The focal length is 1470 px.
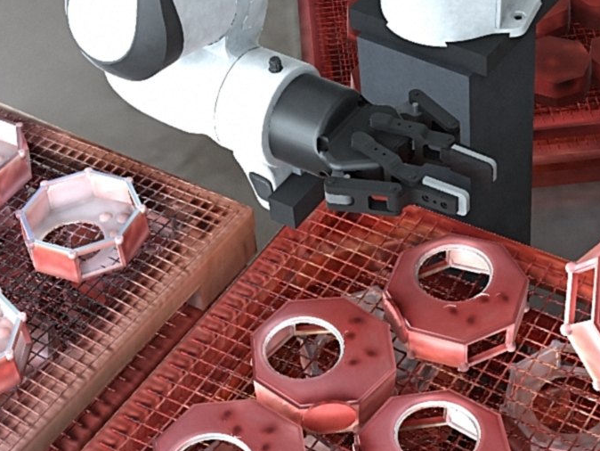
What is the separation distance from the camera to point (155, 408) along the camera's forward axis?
1.207 metres

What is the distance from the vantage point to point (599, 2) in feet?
8.070

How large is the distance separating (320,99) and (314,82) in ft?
0.073

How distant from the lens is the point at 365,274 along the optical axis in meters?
1.412

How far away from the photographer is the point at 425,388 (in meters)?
1.214

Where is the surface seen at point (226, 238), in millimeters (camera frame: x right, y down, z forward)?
(-72, 13, 1445)

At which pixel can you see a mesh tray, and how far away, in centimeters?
(34, 419), 128.6 centimeters

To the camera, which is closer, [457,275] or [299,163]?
[299,163]

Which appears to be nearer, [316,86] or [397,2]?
[316,86]

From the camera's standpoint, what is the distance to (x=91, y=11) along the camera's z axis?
1.087 m

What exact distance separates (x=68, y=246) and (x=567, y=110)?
3.890 feet

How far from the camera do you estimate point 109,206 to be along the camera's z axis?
1478mm

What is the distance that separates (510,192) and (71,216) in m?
0.531

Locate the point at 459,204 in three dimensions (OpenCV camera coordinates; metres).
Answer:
(0.120, -0.016, 1.094)

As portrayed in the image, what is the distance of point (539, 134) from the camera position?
2.317m

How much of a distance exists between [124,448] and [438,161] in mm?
345

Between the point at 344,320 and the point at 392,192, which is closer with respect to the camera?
the point at 392,192

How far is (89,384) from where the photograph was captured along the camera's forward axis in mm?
1320
